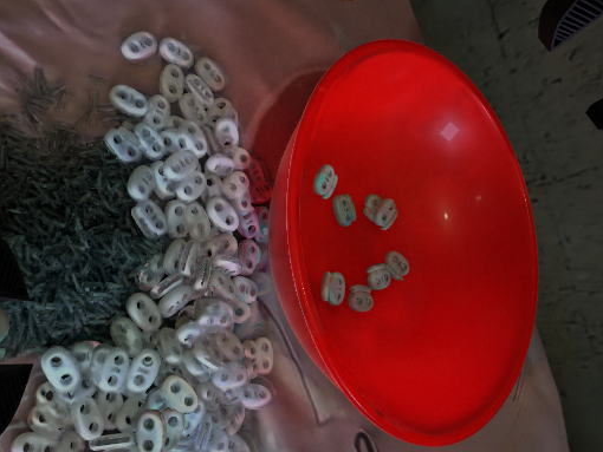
**Question:** how far apart the point at <387, 241> and the red plastic bowl at <472, 246>
In m, please. Format: JSON
**Answer:** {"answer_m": 0.074}

**Question:** Which is further into the scene, the point at <339, 351> or the point at <387, 241>? Format: JSON
**Answer:** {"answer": "point at <387, 241>"}

**Question:** what is distance between the point at <487, 137> and the point at <192, 281>
In m, please. Format: JSON
**Answer:** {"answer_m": 0.264}

**Question:** So how far away from us is the point at <203, 58> in this picture (m)? Format: JSON
**Answer:** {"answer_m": 0.364}

**Question:** Compare the depth of the point at <192, 281> and the red plastic bowl at <472, 246>. Which is farther? Format: JSON
**Answer:** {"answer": "red plastic bowl at <472, 246>"}

